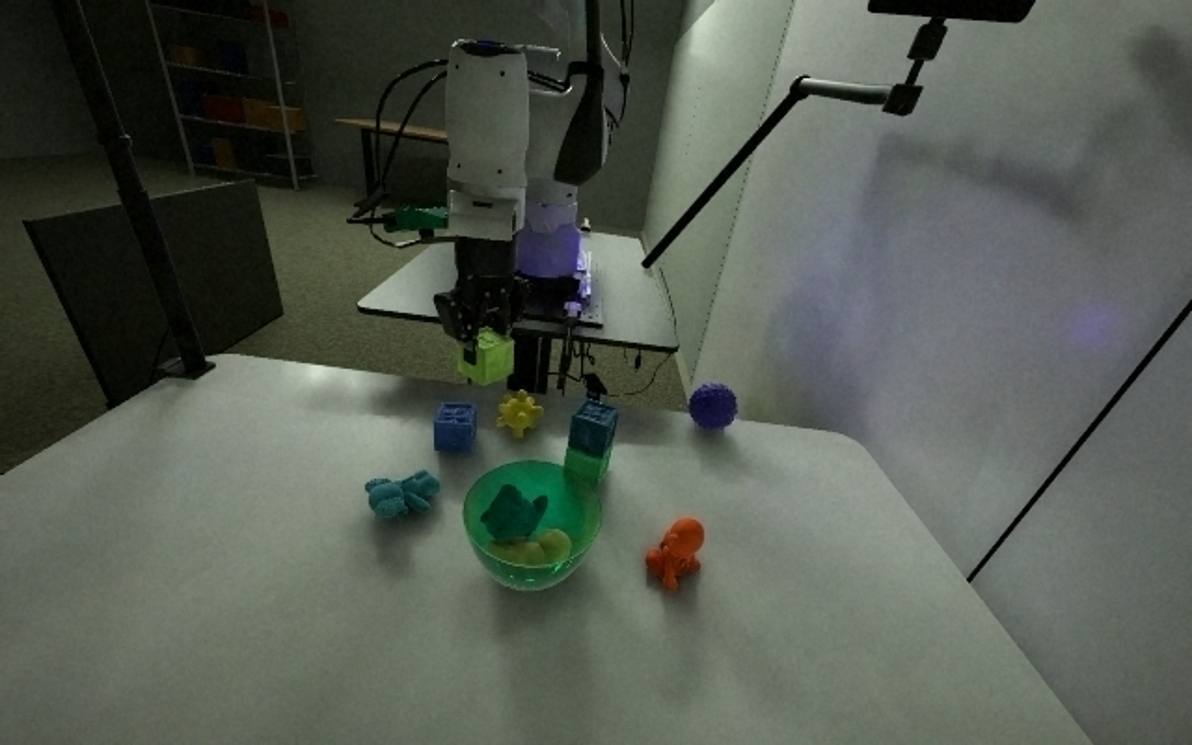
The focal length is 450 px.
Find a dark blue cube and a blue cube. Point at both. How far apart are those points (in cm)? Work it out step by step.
Dark blue cube: at (587, 427), depth: about 61.2 cm
Blue cube: at (457, 431), depth: about 65.4 cm
Offset in the image plane: about 19.1 cm
Depth offset = 65.4 - 61.2 = 4.2 cm
Distance = sqrt(offset in the image plane^2 + depth offset^2) = sqrt(19.1^2 + 4.2^2) = 19.6 cm
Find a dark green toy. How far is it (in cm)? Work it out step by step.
Pixel: (528, 516)
Opposite edges: (492, 503), (538, 526)
Apparent size = sqrt((538 - 492)^2 + (526 - 503)^2) = 51 px
Physical size: about 6.2 cm
Depth = focal length * physical size / apparent size = 450 * 6.2 / 51 = 54.7 cm
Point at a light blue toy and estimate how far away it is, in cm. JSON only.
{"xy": [395, 492], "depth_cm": 54.3}
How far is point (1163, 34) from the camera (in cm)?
45.9
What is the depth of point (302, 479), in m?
0.587
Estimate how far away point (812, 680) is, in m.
0.458
